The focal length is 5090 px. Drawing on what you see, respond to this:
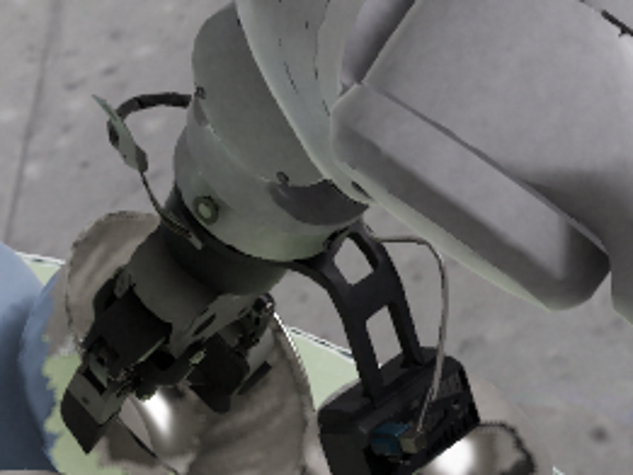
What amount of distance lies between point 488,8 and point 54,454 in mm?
624

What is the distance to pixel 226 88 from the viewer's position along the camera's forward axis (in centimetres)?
191.4

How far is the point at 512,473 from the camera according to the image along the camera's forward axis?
2188mm

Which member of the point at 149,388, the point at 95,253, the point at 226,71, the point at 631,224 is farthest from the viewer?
the point at 95,253

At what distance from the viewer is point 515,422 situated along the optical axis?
7.234 feet

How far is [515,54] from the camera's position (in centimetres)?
158.2

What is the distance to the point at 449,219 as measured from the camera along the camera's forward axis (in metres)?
1.582

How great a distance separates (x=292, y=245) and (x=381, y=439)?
89 mm

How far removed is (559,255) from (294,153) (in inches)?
12.91

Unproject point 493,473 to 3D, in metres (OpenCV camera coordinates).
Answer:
(0.076, 0.101, 2.182)

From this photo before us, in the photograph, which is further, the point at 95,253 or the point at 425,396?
the point at 95,253

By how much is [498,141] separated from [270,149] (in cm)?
34.2

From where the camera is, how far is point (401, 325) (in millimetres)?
2030

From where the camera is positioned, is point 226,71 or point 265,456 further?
point 265,456

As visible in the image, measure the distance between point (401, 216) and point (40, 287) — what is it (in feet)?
2.140

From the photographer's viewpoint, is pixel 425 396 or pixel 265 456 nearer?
pixel 425 396

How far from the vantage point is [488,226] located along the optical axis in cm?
158.0

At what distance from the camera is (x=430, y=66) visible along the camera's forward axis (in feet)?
5.228

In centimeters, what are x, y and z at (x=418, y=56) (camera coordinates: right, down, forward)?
(3.2, -5.7, 159.9)

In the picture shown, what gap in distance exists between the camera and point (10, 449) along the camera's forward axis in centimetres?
220.5

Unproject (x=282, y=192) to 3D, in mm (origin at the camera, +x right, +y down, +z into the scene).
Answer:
(-13, -17, 1956)

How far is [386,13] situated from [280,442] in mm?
583

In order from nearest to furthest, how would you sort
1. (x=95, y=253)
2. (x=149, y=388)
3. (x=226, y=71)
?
(x=226, y=71)
(x=149, y=388)
(x=95, y=253)
